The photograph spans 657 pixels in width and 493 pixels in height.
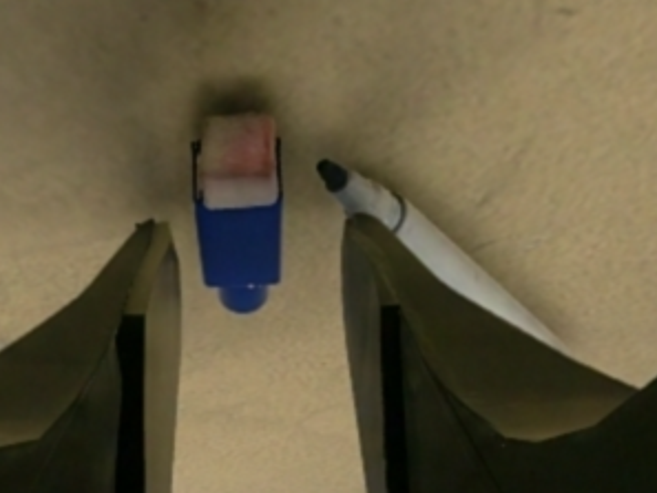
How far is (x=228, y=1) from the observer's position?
12.2 cm

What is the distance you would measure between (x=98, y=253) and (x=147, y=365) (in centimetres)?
6.2

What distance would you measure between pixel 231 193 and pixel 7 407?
5.9 centimetres

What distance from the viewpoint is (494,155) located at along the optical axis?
0.153 meters

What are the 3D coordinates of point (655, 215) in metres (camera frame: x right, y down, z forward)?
(0.053, -0.005, 0.171)

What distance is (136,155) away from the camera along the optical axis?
0.479 feet

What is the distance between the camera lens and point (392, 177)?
0.156m

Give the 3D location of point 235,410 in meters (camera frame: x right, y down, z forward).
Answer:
(-0.021, 0.036, 0.225)

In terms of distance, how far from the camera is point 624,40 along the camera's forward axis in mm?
135

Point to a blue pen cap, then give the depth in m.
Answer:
(244,261), 0.150 m

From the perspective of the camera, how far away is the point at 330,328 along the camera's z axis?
19.6 cm

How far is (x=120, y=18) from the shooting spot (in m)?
0.123

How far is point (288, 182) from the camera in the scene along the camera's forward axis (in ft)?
0.508

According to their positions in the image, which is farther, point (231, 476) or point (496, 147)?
point (231, 476)

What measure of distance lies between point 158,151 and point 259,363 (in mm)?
72
